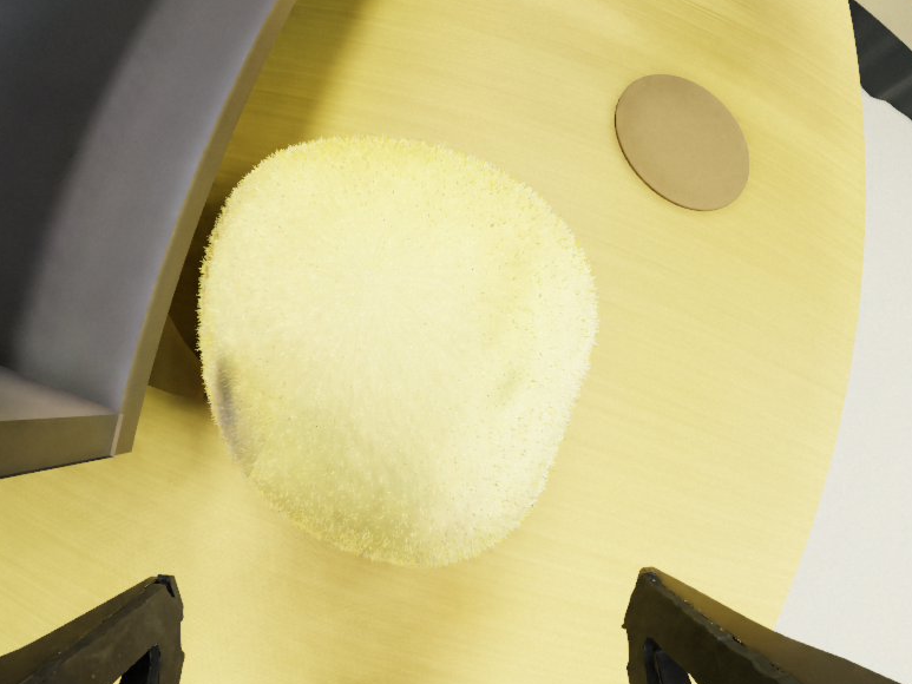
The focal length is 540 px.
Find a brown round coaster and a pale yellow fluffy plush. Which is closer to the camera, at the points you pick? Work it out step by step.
Brown round coaster: at (690, 143), depth ≈ 28.0 cm
Pale yellow fluffy plush: at (452, 376), depth ≈ 17.6 cm
Depths: 17.6 < 28.0
Closer to the camera: pale yellow fluffy plush
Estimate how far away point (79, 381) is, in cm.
16.7
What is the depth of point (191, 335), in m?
0.302
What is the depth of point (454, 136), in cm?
29.2
